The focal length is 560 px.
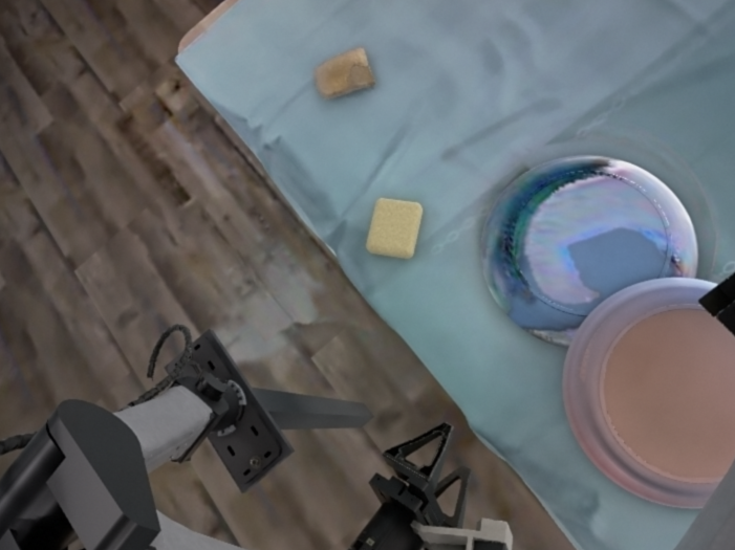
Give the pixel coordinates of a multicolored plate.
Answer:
(573, 264)

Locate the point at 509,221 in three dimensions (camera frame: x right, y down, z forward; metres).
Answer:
(0.177, -0.067, 0.695)

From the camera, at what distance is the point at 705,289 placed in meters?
0.602

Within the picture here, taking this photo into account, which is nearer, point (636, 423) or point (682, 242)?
point (636, 423)

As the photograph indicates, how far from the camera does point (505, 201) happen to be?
713 millimetres

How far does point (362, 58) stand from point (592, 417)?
23.04 inches

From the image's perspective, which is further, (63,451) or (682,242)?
(682,242)

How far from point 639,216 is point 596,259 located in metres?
0.072

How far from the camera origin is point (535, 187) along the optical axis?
69.8 centimetres

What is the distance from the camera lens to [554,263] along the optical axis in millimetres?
669

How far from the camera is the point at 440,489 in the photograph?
642 millimetres

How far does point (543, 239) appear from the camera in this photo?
2.227 ft

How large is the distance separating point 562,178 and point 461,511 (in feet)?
1.348

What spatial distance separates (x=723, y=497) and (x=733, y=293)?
24.1 cm

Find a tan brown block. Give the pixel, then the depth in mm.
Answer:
(337, 72), 833 mm

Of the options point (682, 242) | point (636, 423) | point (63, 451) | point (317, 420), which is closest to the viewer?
point (63, 451)

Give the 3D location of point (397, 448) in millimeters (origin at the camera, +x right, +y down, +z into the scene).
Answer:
(32, 182, 589)

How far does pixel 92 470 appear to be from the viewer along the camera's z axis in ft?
1.109

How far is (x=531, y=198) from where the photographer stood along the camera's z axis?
695 millimetres
